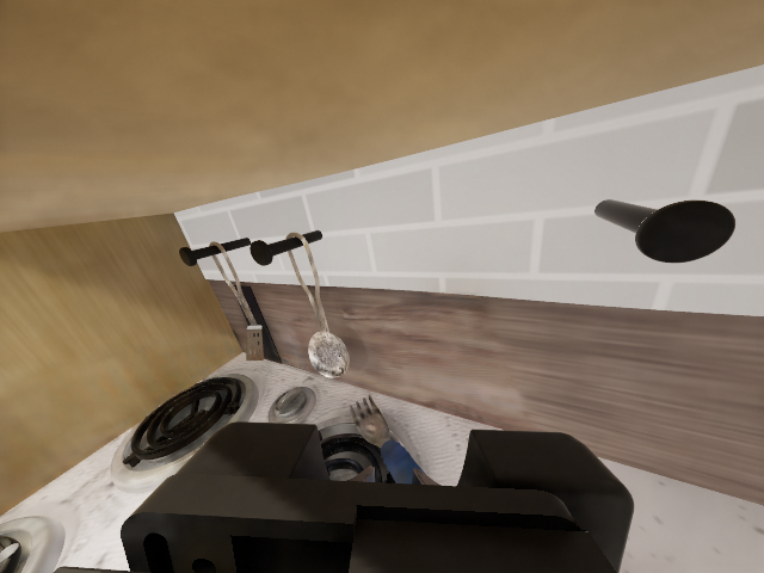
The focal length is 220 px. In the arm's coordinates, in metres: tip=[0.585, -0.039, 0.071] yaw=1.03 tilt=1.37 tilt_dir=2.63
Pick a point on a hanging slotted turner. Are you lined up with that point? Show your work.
Hanging slotted turner: at (253, 327)
Where the gripper would land, going straight down: (404, 522)
Gap right in the picture ≈ -0.162 m
Gap up in the picture ≈ 0.138 m
Picture right, in the arm's axes = (cos(yaw), sin(yaw)) = (cos(1.03), sin(1.03)) = (0.515, 0.857)
Picture up, in the arm's axes = (-sin(yaw), cos(yaw)) = (-0.857, 0.515)
Move = gap right * picture right + gap up * picture up = -0.162 * (0.515, 0.857) + 0.138 * (-0.857, 0.515) = (-0.202, -0.068) m
Goal = tip + move = (0.585, -0.039) + (-0.202, -0.068) = (0.383, -0.107) m
Distance to move = sqrt((-0.202)^2 + (-0.068)^2) = 0.213 m
Lined up (within 0.02 m)? 0.213 >= 0.02, so no
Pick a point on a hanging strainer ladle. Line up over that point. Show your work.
Hanging strainer ladle: at (327, 373)
Where the gripper would land, going straight down: (404, 522)
Gap right in the picture ≈ -0.068 m
Gap up in the picture ≈ 0.093 m
Picture right, in the arm's axes = (cos(yaw), sin(yaw)) = (cos(1.03), sin(1.03)) = (0.515, 0.857)
Picture up, in the arm's axes = (-sin(yaw), cos(yaw)) = (-0.857, 0.515)
Move = gap right * picture right + gap up * picture up = -0.068 * (0.515, 0.857) + 0.093 * (-0.857, 0.515) = (-0.115, -0.010) m
Goal = tip + move = (0.585, -0.039) + (-0.115, -0.010) = (0.470, -0.049) m
Distance to move = sqrt((-0.115)^2 + (-0.010)^2) = 0.115 m
Lined up before moving (within 0.02 m)? 0.115 >= 0.02, so no
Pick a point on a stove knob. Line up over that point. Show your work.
Stove knob: at (294, 396)
Where the gripper would land, going straight down: (404, 522)
Gap right in the picture ≈ -0.122 m
Gap up in the picture ≈ 0.105 m
Picture right, in the arm's axes = (cos(yaw), sin(yaw)) = (cos(1.03), sin(1.03)) = (0.515, 0.857)
Picture up, in the arm's axes = (-sin(yaw), cos(yaw)) = (-0.857, 0.515)
Move = gap right * picture right + gap up * picture up = -0.122 * (0.515, 0.857) + 0.105 * (-0.857, 0.515) = (-0.153, -0.050) m
Goal = tip + move = (0.585, -0.039) + (-0.153, -0.050) = (0.432, -0.089) m
Distance to move = sqrt((-0.153)^2 + (-0.050)^2) = 0.161 m
Lined up before moving (within 0.02 m)? 0.161 >= 0.02, so no
